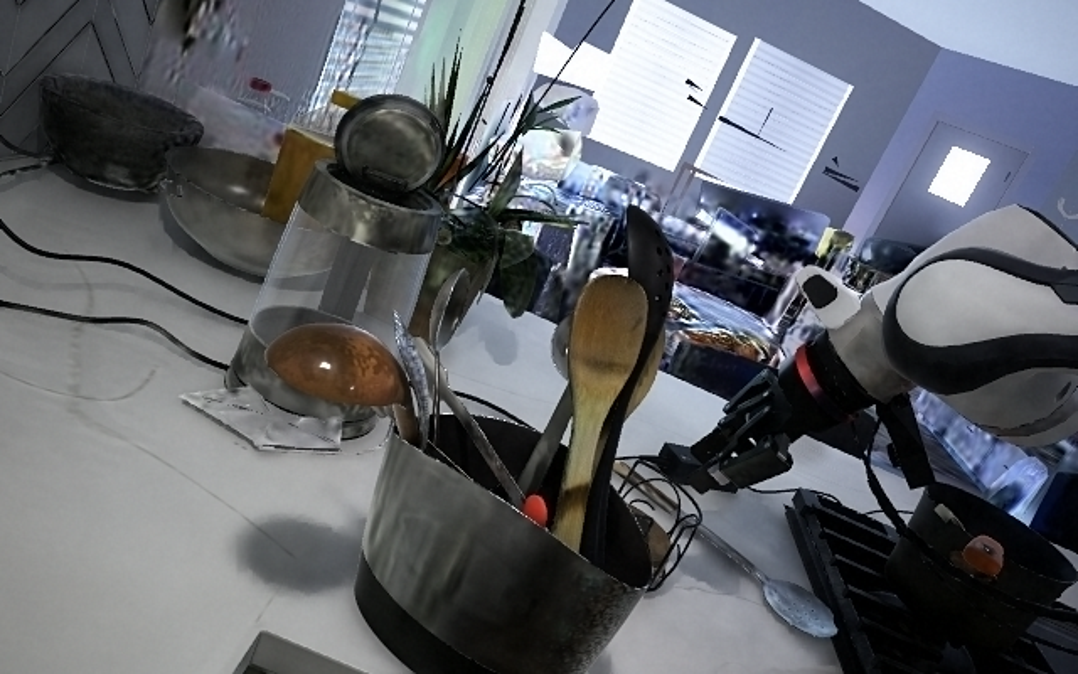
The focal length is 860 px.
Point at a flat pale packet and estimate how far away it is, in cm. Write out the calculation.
Pixel: (245, 403)
Edge pixels: (193, 392), (340, 446)
Apparent size = sqrt((340 - 193)^2 + (446 - 392)^2) = 157 px
Real size ≈ 14.1 cm
Depth = focal length * real size / apparent size = 860 * 14.1 / 157 = 77.2 cm
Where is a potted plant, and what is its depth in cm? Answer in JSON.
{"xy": [517, 292], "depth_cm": 109.9}
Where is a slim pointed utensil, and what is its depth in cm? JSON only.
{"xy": [401, 337], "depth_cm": 53.5}
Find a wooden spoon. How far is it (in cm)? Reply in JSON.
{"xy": [602, 354], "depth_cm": 59.5}
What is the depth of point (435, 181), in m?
1.114
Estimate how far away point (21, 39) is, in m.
1.073
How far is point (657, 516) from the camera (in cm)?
97.3
